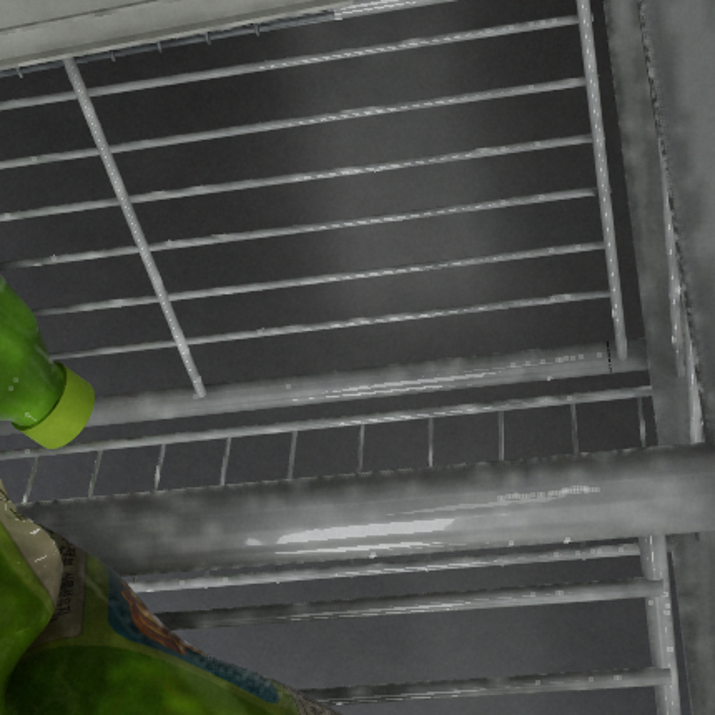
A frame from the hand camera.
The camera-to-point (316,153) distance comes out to 95.4 centimeters.
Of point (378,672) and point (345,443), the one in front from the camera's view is point (345,443).
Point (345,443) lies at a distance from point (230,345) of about 13.0 centimeters.
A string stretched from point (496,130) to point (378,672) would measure 60.8 centimeters.
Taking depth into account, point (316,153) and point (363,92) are 5.6 centimeters apart.
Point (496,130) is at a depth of 93.5 centimeters.
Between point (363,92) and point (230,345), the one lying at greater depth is point (230,345).
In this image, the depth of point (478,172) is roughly 95.8 centimeters.
